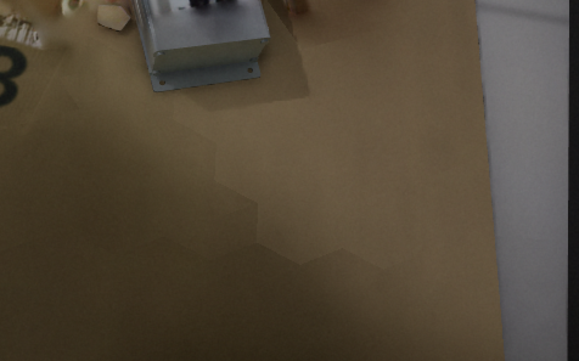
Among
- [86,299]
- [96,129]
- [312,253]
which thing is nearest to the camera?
[86,299]

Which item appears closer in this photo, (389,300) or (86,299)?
(86,299)

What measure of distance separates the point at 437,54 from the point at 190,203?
9.28 inches

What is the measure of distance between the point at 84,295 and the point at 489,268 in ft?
0.937

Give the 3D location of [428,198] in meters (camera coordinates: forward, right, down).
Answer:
(0.401, 0.100, 0.014)

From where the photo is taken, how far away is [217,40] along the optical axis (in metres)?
0.335

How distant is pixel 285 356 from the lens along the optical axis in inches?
13.24

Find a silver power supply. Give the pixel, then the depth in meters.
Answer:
(187, 41), 0.328 meters

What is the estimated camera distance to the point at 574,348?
0.407 metres

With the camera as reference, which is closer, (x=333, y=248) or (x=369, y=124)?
(x=333, y=248)

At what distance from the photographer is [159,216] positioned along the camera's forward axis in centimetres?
33.0

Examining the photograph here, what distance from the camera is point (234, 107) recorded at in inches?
14.43

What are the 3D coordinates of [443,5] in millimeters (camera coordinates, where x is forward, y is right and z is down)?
(452, 124, -143)

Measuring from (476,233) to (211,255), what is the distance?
0.200 meters

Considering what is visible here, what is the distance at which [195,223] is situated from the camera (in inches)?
13.28

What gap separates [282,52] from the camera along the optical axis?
390 millimetres

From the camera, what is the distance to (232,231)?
34.5 centimetres

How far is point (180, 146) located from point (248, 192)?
0.181 ft
